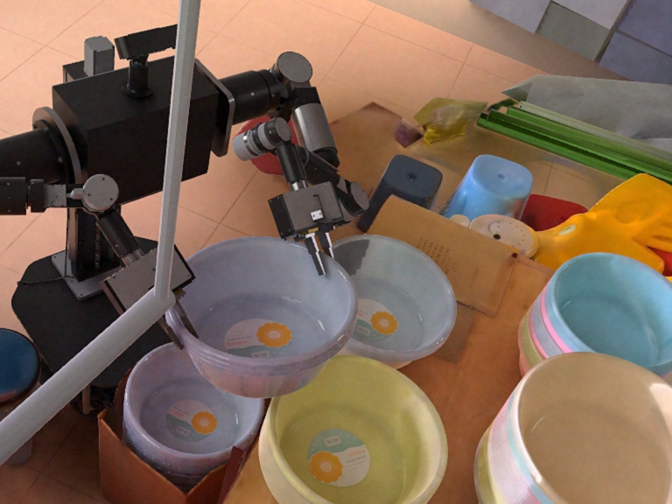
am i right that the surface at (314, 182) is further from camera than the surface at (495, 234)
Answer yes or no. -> No.
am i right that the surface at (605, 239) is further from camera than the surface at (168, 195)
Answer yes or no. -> Yes.
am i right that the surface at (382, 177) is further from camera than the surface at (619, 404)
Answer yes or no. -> Yes.
